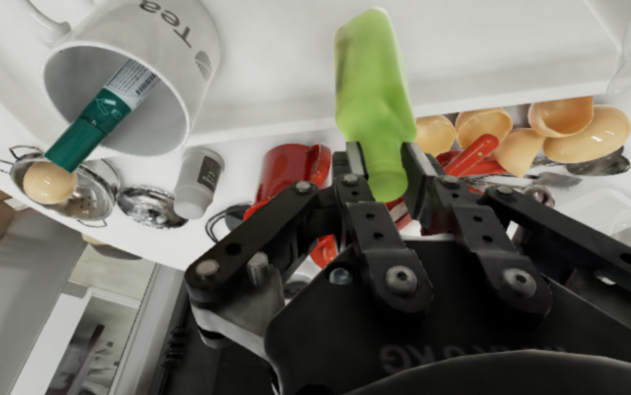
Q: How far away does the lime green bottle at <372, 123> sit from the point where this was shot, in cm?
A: 15.4
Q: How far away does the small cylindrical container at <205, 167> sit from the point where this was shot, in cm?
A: 33.8
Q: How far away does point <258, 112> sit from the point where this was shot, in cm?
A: 29.5
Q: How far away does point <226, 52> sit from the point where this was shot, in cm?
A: 26.8
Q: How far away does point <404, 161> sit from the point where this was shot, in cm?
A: 15.4
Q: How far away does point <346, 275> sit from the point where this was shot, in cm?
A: 8.4
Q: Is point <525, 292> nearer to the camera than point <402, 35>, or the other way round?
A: point <525, 292>
